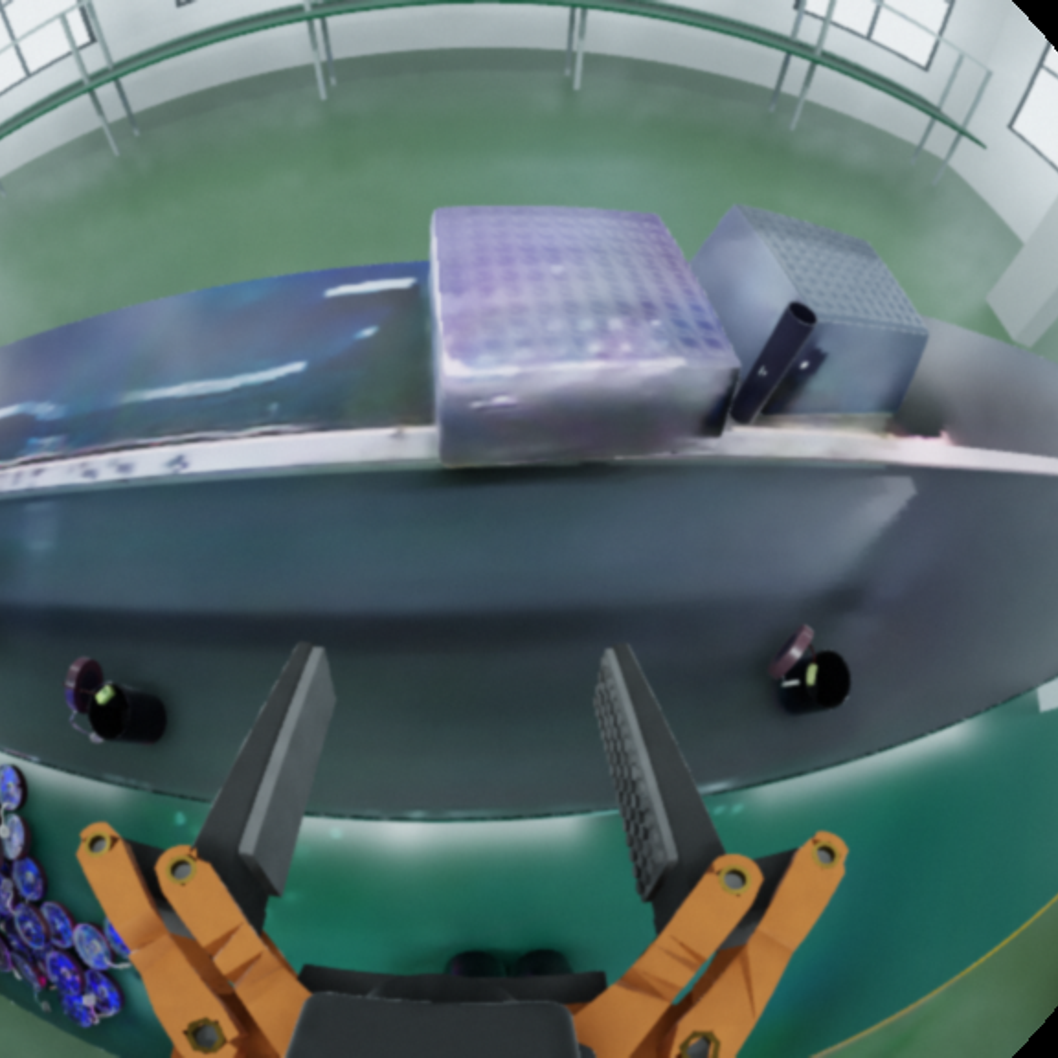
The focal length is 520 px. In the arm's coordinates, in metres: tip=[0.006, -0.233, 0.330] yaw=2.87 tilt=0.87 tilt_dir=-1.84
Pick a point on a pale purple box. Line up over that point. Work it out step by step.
Pale purple box: at (577, 362)
Going straight down, the gripper lands at: (475, 720)
Error right in the image: about 0.104 m
Error up in the image: about 0.326 m
Image right, in the arm's axes = (cos(yaw), sin(yaw)) = (cos(2.87), sin(2.87)) = (-0.963, 0.268)
Image up, in the arm's axes = (-sin(yaw), cos(yaw)) = (-0.268, -0.963)
Move = error right * image right + error up * image up = 0.104 * (-0.963, 0.268) + 0.326 * (-0.268, -0.963) = (-0.188, -0.286) m
New position = tip + move = (0.006, -0.233) + (-0.188, -0.286) = (-0.182, -0.519) m
Length of the move = sqrt((-0.188)^2 + (-0.286)^2) = 0.342 m
Lined up already (within 0.02 m)? 0.342 >= 0.02, so no
